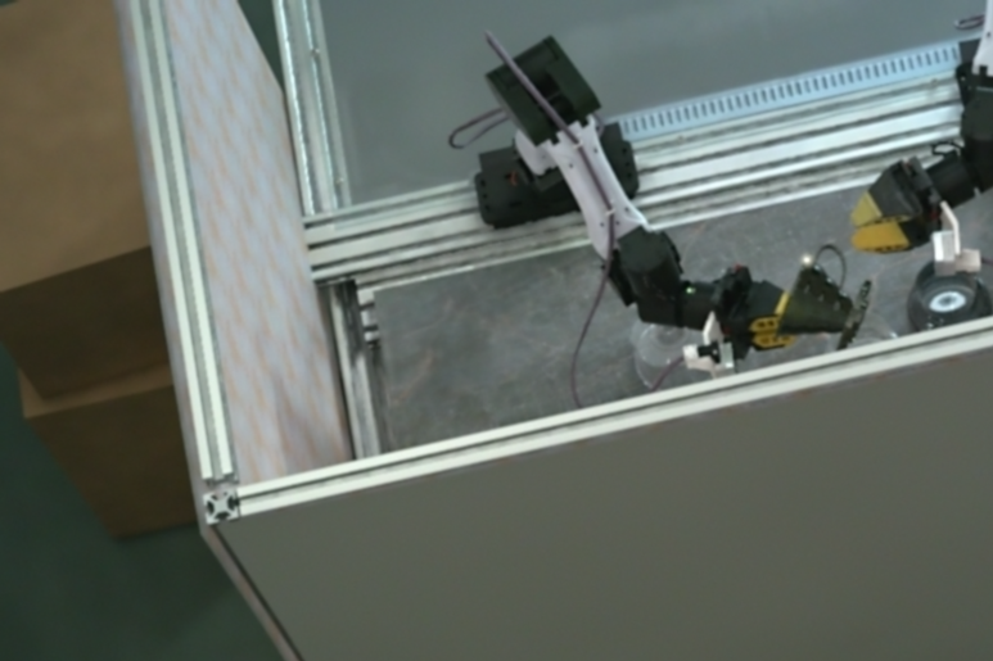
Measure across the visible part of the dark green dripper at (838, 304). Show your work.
Actual span ≈ 8.9 cm
Endpoints: (792, 287), (864, 314)
Apparent span = sqrt((864 - 792)^2 + (314 - 287)^2) = 77 px
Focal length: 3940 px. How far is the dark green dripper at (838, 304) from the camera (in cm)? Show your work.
Depth = focal length * actual span / apparent span = 3940 * 8.9 / 77 = 455.4 cm
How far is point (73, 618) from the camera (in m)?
5.597
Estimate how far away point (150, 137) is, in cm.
383.4
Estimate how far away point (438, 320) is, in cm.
484.4
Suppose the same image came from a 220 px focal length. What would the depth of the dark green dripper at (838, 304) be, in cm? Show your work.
Depth = focal length * actual span / apparent span = 220 * 8.9 / 77 = 25.4 cm
